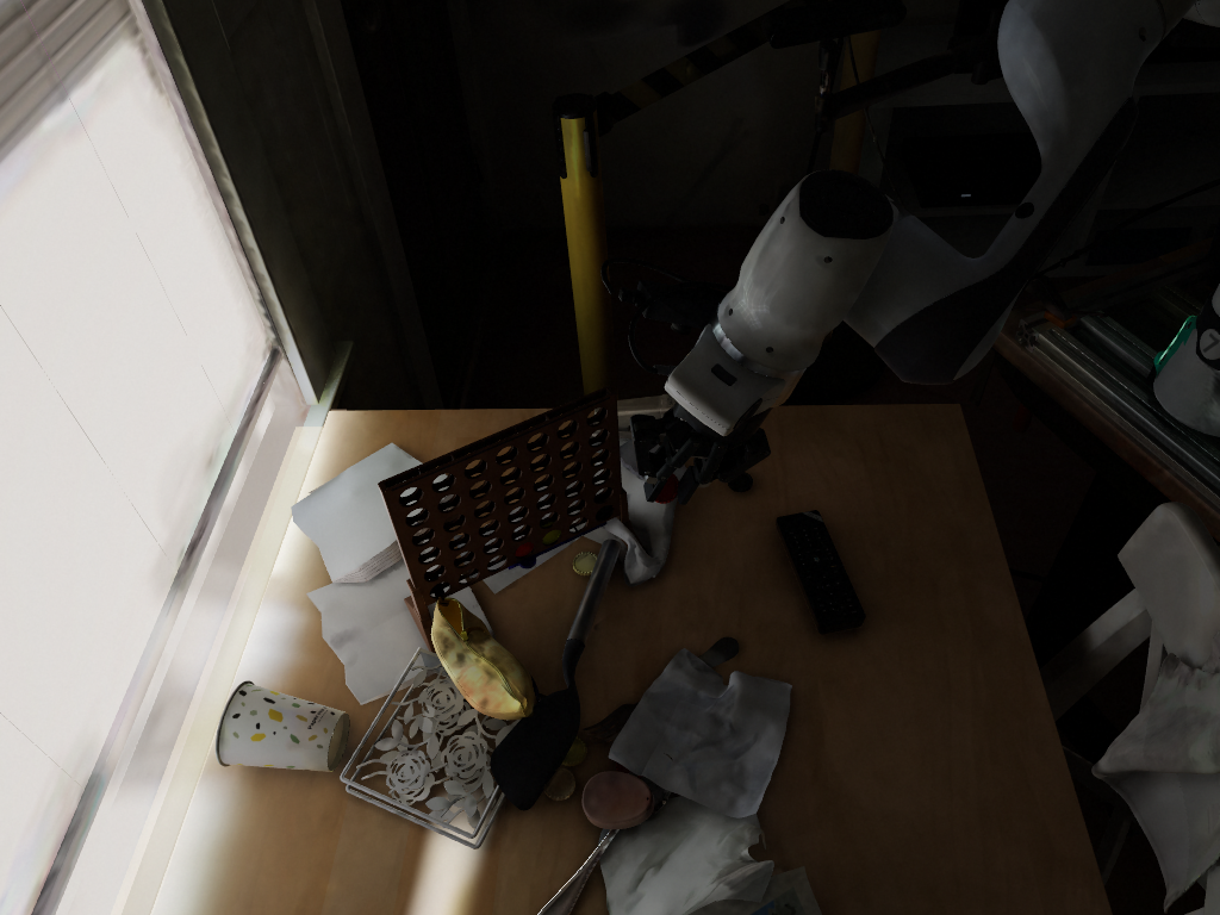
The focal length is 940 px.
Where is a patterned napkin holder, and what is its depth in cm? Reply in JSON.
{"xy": [440, 802], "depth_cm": 90.6}
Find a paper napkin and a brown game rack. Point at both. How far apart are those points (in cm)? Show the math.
Paper napkin: pixel (728, 723), depth ~ 95.7 cm
Brown game rack: pixel (460, 478), depth ~ 93.6 cm
Gap in the image plane ~ 37.0 cm
Depth gap = 95.7 - 93.6 = 2.1 cm
Straight-line distance = sqrt(gap in the image plane**2 + depth gap**2) = sqrt(37.0**2 + 2.1**2) = 37.1 cm
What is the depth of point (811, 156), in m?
2.559
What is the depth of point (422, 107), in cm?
211.9
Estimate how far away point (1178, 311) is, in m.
1.352
